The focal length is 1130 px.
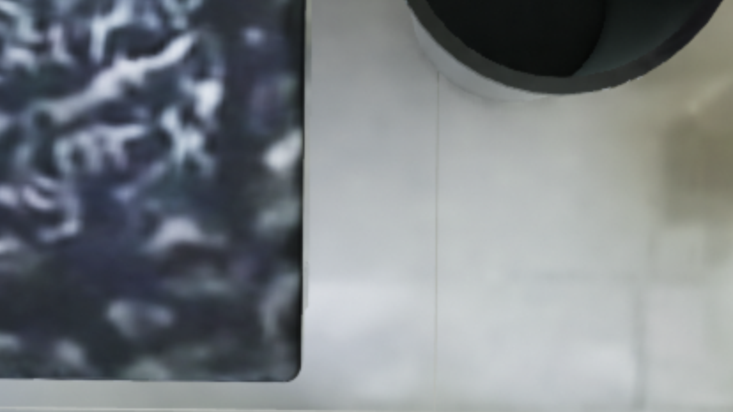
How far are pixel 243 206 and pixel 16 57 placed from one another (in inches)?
2.42

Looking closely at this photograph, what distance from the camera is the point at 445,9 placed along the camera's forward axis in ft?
3.54

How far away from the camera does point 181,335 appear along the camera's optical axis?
0.829ft

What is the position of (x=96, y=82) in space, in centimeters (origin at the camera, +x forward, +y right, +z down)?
(25.4, -6.1, -2.8)

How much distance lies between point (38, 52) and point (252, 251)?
66 millimetres

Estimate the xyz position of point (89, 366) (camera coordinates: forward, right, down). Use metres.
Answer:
(0.252, -0.062, 0.036)

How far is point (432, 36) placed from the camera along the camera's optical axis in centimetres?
80.2

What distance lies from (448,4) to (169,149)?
85.3 centimetres

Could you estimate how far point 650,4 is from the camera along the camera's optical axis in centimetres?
94.6

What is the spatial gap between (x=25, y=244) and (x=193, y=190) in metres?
0.04

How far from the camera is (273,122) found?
25.4cm

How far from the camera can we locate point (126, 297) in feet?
0.83

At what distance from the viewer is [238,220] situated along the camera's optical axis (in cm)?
25.4

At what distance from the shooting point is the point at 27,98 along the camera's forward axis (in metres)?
0.25

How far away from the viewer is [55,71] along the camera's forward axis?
0.834ft

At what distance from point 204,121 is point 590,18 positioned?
87.7 centimetres

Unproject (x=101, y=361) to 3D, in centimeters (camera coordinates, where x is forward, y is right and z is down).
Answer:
(25.2, -5.9, 3.5)

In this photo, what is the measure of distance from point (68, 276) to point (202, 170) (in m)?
0.04
